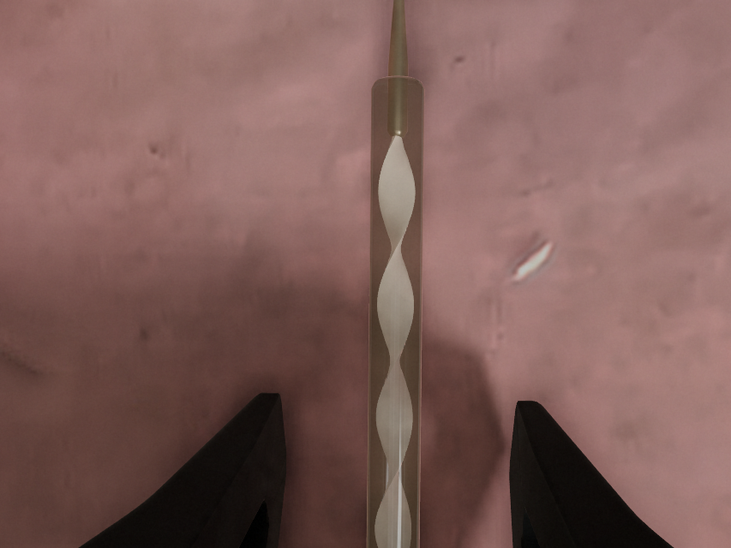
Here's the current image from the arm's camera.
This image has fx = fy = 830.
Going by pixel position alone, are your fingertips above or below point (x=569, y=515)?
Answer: above
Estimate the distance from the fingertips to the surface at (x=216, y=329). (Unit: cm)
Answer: 3.2
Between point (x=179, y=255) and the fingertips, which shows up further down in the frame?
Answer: the fingertips
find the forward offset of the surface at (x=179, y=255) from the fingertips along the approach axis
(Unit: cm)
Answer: 2.1
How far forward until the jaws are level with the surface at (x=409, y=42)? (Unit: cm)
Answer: 3.8
